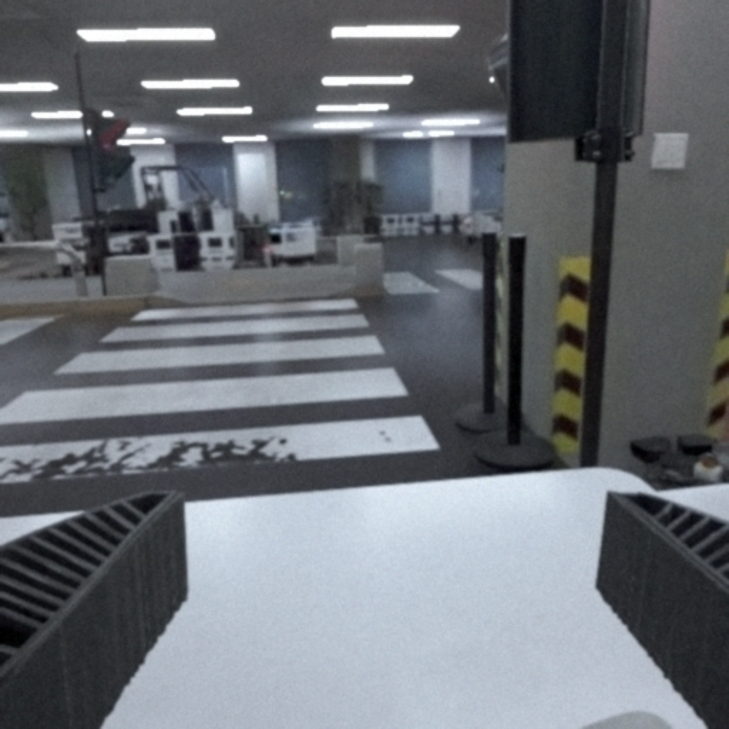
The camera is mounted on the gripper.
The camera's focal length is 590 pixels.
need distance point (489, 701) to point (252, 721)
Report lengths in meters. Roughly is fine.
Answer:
0.14 m
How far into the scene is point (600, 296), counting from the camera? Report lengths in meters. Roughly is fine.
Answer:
1.45 m
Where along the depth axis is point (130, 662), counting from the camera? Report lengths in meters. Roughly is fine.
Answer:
0.11 m
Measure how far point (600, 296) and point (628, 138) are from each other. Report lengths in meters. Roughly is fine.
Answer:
0.37 m
